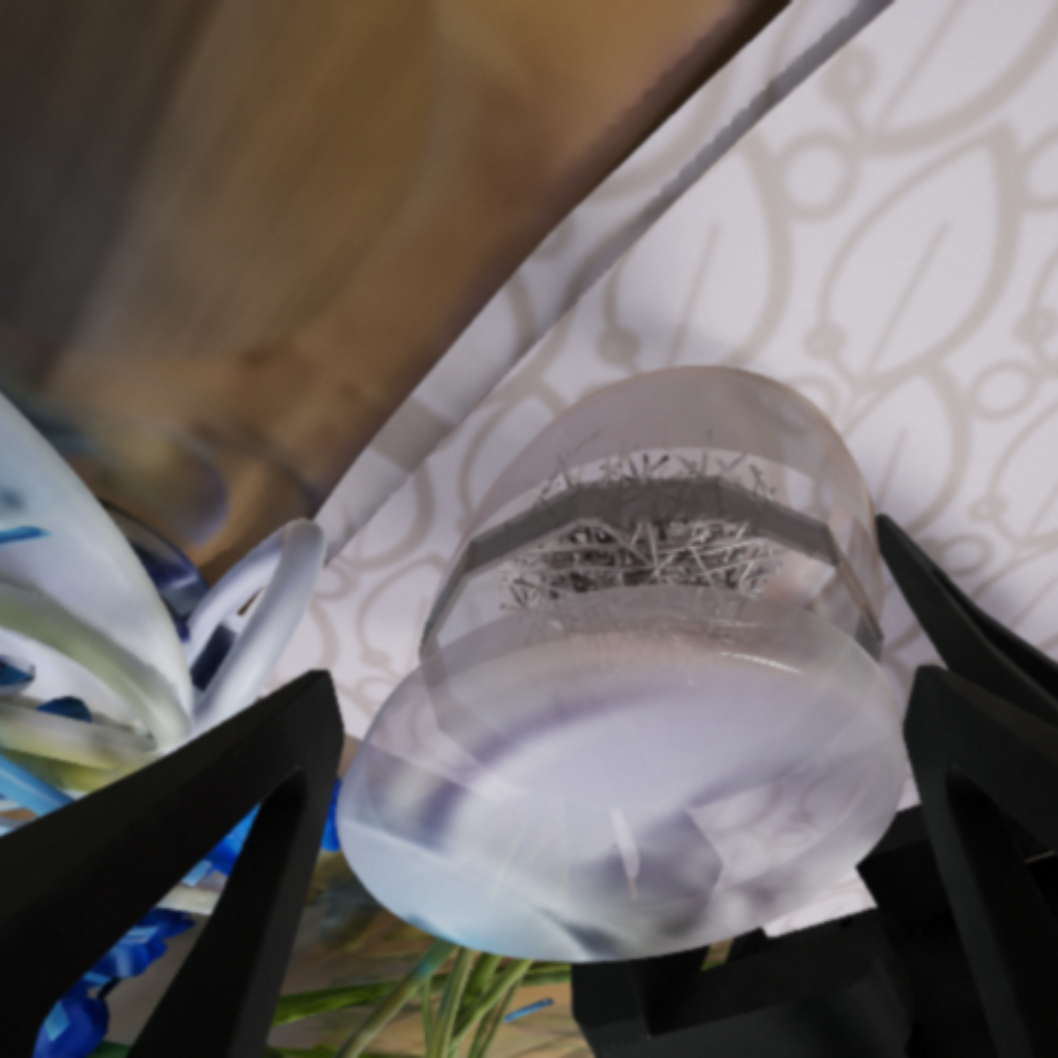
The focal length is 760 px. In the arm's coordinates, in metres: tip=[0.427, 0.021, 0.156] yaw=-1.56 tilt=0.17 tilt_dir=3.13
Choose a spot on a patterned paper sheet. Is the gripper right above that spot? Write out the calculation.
Patterned paper sheet: at (772, 78)
Spot straight below the gripper: (616, 457)
Offset right in the image ≈ 0.026 m
Offset up in the image ≈ 0.072 m
Image right, in the arm's axes = (cos(yaw), sin(yaw)) = (cos(-1.56), sin(-1.56)) = (0.011, -1.000)
Image up, in the arm's axes = (-sin(yaw), cos(yaw)) = (1.000, 0.011)
Move = offset right * image right + offset up * image up = 0.026 * (0.011, -1.000) + 0.072 * (1.000, 0.011) = (0.072, -0.025) m
Target = tip + move = (0.427, 0.021) + (0.072, -0.025) = (0.499, -0.004) m
Distance to move = sqrt(0.072^2 + (-0.025)^2) = 0.076 m
Lined up (within 0.02 m)? 0.076 >= 0.02, so no
